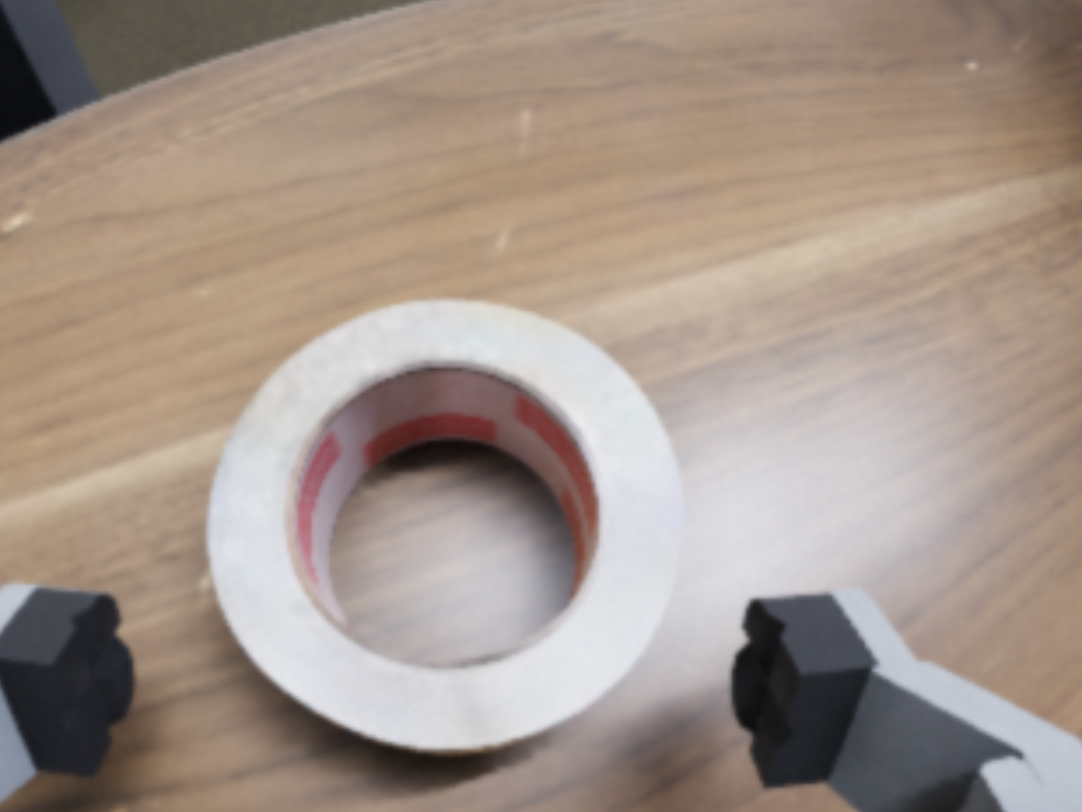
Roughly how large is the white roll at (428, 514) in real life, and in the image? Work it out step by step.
Real span ≈ 6.6 cm
Edges: (238, 420), (657, 629)
Span in pixels = √((657 - 238)² + (629 - 420)²) = 468 px
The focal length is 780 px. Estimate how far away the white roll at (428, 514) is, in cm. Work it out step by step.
Distance from the camera = focal length · real span / span in pixels = 780 · 6.6 / 468 = 11.0 cm
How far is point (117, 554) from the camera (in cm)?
13.1
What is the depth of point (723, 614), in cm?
12.7
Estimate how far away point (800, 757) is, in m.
0.077
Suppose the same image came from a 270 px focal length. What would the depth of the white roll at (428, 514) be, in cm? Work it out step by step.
Distance from the camera = focal length · real span / span in pixels = 270 · 6.6 / 468 = 3.8 cm
